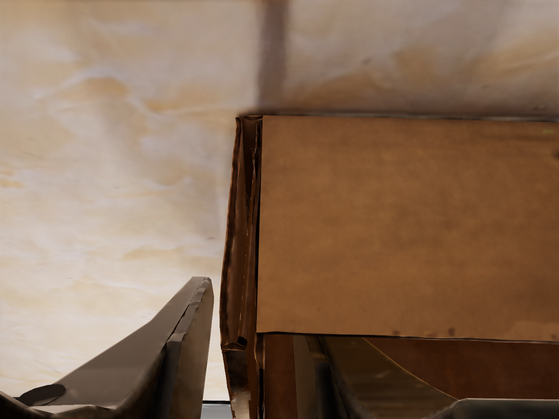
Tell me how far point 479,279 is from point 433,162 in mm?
27

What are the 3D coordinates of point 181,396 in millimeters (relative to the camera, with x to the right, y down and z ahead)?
(-18, 34, 99)

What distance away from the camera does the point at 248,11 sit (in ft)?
0.317

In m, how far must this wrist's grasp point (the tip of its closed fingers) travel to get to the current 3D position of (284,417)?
0.056

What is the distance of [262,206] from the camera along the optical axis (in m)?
0.103

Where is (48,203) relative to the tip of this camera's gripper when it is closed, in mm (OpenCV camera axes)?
(-55, -19, 4)

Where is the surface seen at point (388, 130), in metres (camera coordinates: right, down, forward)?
(0.023, -0.017, 0.115)

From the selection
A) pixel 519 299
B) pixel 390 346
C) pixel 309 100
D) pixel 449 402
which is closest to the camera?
pixel 449 402

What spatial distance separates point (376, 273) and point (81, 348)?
0.191 m

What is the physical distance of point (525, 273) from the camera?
9.7cm

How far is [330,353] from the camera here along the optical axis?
9.5 centimetres

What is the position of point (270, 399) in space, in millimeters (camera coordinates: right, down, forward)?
(-3, 60, 174)

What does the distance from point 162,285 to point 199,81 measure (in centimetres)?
9.8

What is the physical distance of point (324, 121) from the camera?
0.116m

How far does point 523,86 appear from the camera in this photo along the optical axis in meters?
0.111

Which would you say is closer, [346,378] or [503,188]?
[346,378]

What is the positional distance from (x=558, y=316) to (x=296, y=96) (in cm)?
6.4

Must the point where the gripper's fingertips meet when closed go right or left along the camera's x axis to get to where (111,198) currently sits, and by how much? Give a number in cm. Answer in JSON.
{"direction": "left", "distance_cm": 3.7}

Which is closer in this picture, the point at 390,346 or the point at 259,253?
the point at 259,253

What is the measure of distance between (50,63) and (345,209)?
6.4 cm

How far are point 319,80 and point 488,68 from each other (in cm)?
3.3

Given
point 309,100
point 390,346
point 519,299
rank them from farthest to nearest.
point 390,346 → point 309,100 → point 519,299

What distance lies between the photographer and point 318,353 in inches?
3.89

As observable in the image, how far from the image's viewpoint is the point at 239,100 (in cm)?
11.5

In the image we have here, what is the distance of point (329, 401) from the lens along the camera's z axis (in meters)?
0.089

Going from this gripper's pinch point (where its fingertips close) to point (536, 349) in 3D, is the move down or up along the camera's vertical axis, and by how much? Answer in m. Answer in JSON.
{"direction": "down", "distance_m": 0.030}
